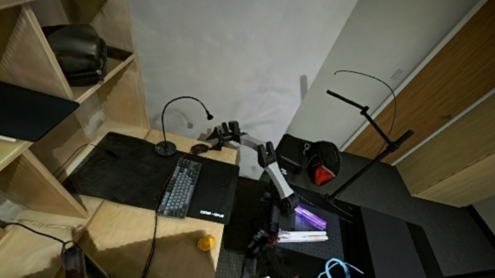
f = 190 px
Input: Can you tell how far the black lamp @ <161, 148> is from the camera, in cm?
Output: about 114.8 cm
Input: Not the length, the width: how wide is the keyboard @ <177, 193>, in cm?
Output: about 13.3 cm
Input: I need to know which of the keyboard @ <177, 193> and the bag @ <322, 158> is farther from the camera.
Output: the bag
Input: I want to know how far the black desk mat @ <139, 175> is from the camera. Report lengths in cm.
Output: about 102.7 cm
